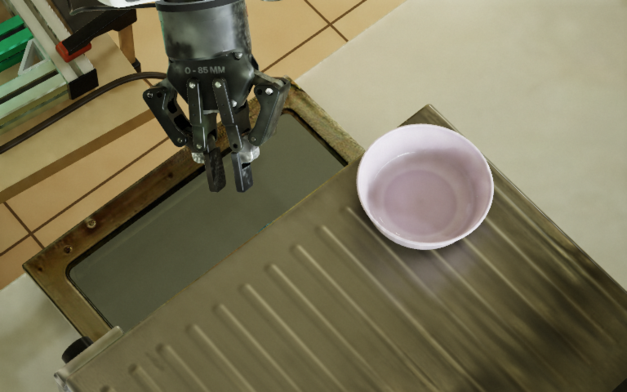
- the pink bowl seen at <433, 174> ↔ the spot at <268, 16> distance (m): 1.56
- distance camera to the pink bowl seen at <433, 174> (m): 1.23
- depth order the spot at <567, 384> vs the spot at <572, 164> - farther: spot at <572, 164>
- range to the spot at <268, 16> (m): 2.74
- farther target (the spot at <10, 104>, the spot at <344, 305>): spot at <10, 104>
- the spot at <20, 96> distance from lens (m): 1.68
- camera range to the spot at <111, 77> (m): 1.75
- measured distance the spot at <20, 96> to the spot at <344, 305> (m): 0.67
